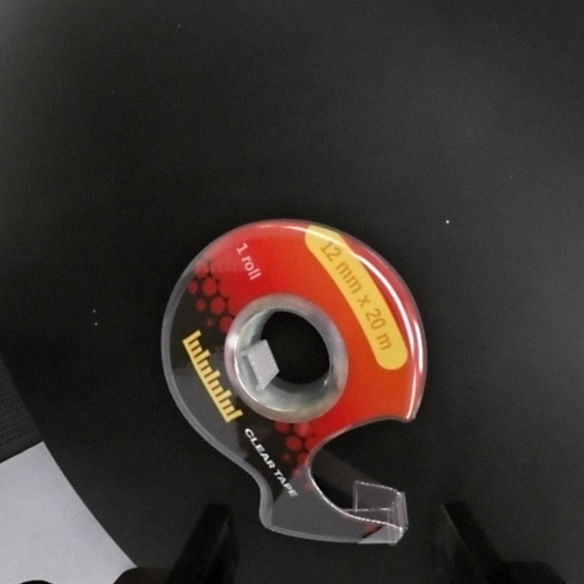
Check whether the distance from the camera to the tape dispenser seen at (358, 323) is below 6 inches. Yes.
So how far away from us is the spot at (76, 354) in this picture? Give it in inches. 4.6 inches.
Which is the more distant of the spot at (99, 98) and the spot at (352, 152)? The spot at (99, 98).
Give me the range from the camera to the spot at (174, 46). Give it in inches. 4.0 inches.
